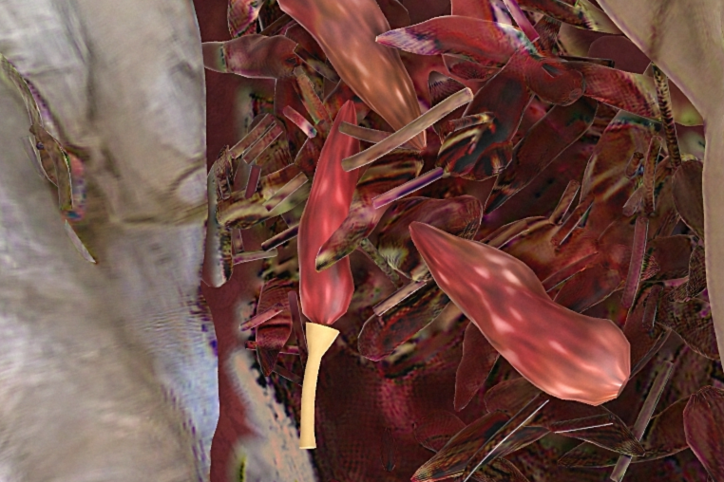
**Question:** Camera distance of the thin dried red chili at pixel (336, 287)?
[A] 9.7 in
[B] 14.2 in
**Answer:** [A] 9.7 in

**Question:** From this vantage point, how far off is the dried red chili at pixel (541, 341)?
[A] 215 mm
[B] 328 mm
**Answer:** [A] 215 mm

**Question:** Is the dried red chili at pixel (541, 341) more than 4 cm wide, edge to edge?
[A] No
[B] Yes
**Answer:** [A] No

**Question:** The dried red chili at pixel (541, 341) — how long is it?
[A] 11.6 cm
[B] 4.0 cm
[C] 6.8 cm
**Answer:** [C] 6.8 cm

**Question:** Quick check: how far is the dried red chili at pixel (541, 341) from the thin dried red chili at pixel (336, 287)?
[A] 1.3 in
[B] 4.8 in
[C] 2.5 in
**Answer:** [C] 2.5 in

